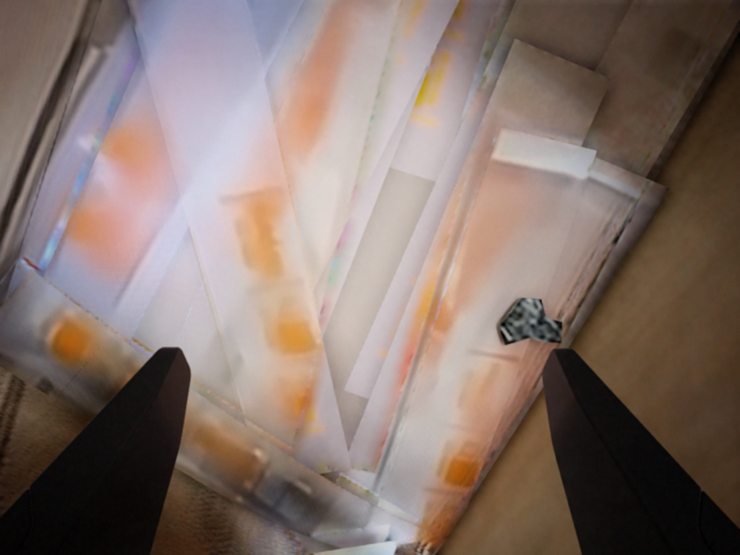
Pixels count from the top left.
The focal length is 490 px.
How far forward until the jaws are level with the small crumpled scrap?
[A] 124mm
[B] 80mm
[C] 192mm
[B] 80mm
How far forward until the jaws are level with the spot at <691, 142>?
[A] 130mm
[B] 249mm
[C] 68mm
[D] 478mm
[A] 130mm
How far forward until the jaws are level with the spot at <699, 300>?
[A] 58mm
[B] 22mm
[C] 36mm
[A] 58mm
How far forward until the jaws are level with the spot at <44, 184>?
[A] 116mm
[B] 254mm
[A] 116mm
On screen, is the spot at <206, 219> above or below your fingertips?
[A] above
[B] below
[A] above
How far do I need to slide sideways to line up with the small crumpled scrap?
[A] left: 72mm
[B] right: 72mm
[B] right: 72mm
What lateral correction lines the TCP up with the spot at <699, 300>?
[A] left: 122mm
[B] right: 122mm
[B] right: 122mm
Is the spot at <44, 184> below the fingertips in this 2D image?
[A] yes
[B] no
[B] no
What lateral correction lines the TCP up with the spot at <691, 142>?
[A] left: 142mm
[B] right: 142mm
[B] right: 142mm
